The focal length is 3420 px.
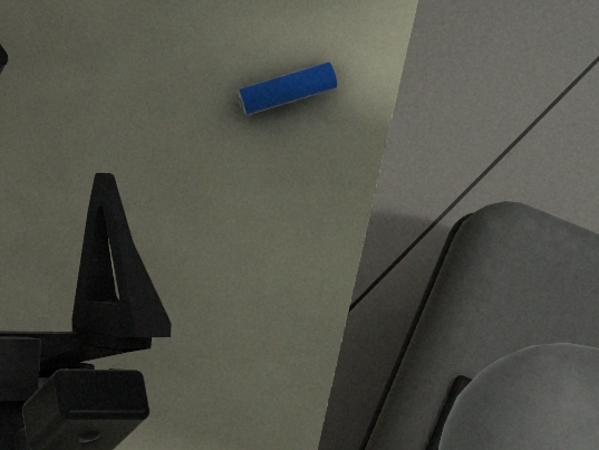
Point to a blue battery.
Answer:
(296, 80)

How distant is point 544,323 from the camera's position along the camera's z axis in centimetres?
227.5

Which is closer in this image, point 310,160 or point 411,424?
point 310,160

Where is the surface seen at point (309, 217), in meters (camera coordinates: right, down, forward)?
(0.005, -0.004, 1.720)

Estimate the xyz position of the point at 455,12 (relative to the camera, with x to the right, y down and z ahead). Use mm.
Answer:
(116, -157, 2538)

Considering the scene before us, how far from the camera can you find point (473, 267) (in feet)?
7.512

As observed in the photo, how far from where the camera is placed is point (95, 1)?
1.747 meters

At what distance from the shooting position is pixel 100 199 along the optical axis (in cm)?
155.9

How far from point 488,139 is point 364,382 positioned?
0.206 metres

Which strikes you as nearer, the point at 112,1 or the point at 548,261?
the point at 112,1

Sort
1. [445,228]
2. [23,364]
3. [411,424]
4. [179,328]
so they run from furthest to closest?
[445,228], [411,424], [179,328], [23,364]

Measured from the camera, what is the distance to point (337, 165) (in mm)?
1728

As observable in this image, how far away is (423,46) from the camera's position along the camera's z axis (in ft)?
8.301

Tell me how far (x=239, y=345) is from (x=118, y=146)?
0.120 metres

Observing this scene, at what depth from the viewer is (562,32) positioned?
2537 mm

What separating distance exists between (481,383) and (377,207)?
4.374 ft

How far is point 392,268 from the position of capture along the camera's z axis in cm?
248.3

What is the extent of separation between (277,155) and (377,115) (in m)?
0.055
